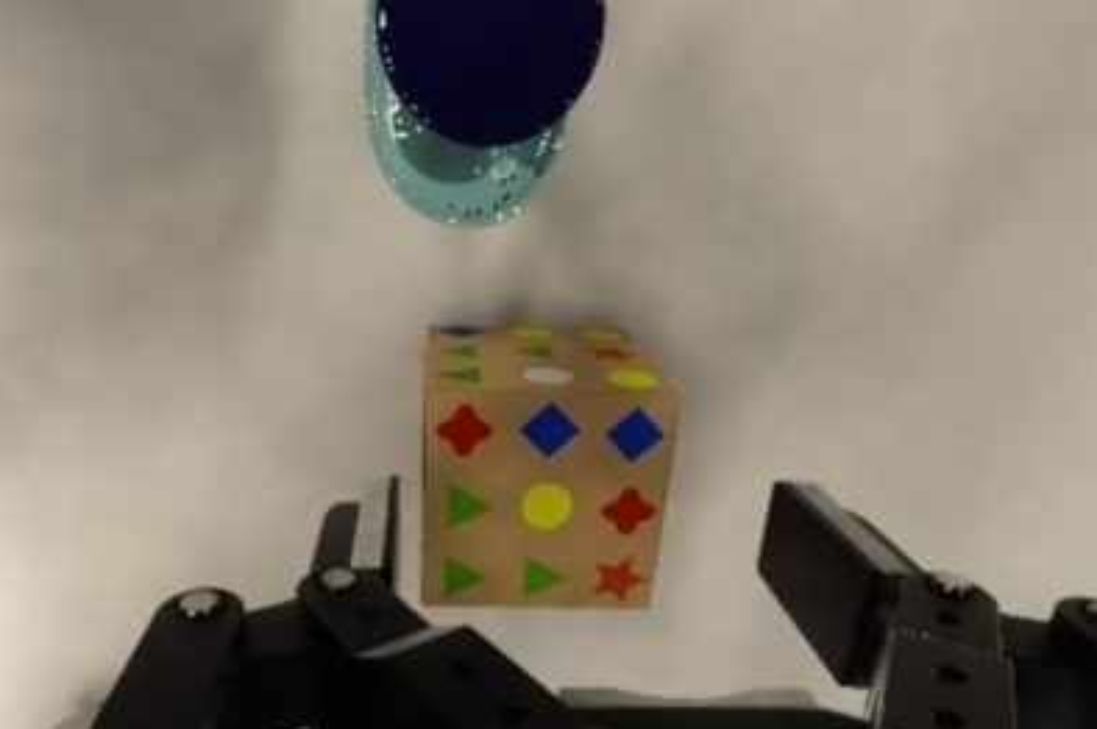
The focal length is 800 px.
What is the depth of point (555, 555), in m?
0.179
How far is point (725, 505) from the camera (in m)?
0.236
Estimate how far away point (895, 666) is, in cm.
9.2
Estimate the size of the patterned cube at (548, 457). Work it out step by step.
Real size: about 7.0 cm
Edge pixels: (545, 608), (552, 328)
Size in the image = sqrt((552 - 545)^2 + (608 - 328)^2) = 280 px
